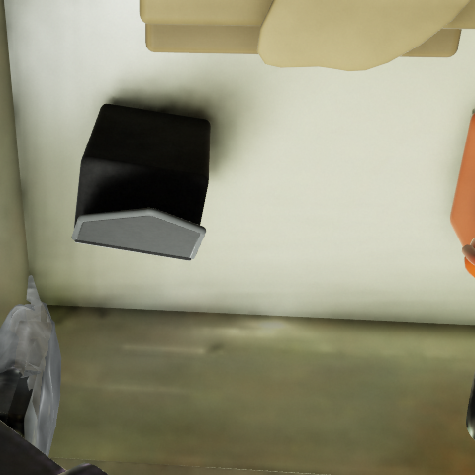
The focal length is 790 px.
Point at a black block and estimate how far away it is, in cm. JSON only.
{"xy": [141, 180], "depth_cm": 37.2}
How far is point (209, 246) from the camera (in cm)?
47.6
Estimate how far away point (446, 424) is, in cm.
41.3
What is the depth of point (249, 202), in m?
0.46
